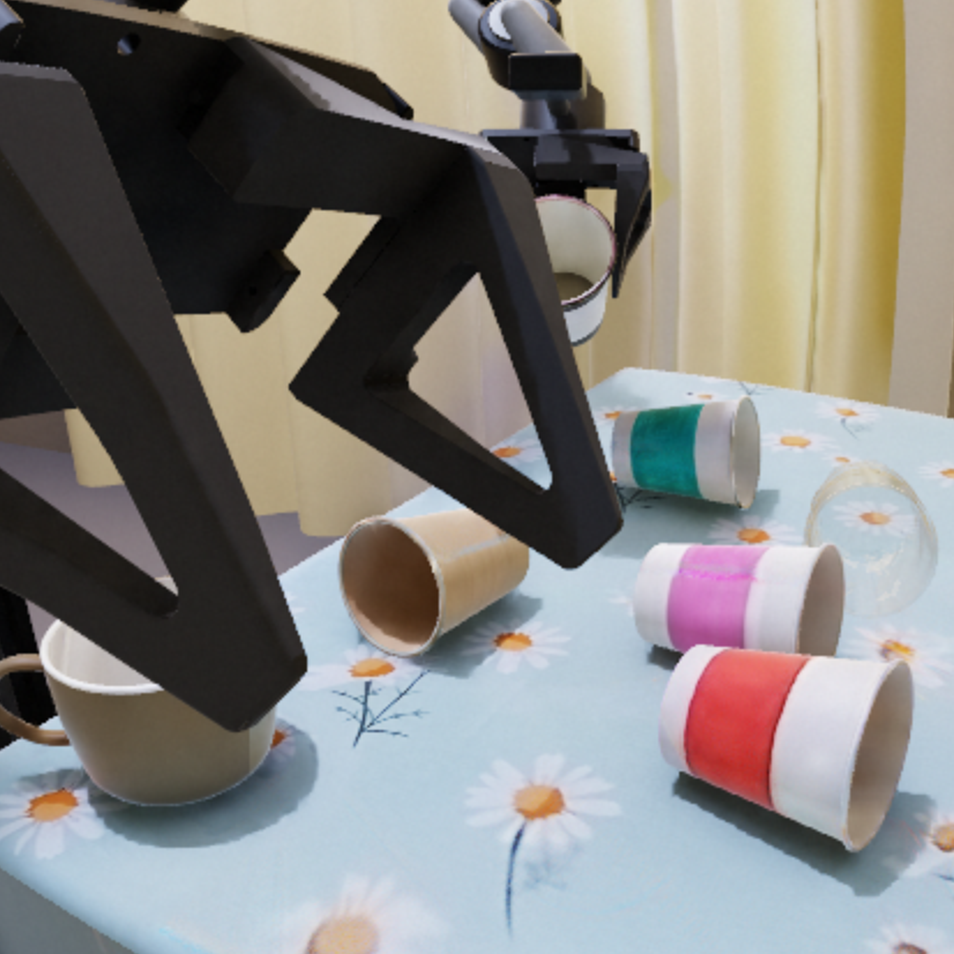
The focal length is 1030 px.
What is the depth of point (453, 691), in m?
0.509
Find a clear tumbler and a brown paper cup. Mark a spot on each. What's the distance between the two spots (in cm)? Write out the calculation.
Clear tumbler: pixel (890, 518), depth ≈ 57.0 cm
Brown paper cup: pixel (419, 560), depth ≈ 58.9 cm
Gap across the image ≈ 29.5 cm
Depth gap = 58.9 − 57.0 = 1.9 cm
Distance = √(gap across the image² + depth gap²) = √(29.5² + 1.9²) = 29.6 cm
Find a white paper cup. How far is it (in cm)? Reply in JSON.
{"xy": [777, 758], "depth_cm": 36.5}
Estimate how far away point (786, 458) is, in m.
0.758
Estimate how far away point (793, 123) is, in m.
1.164
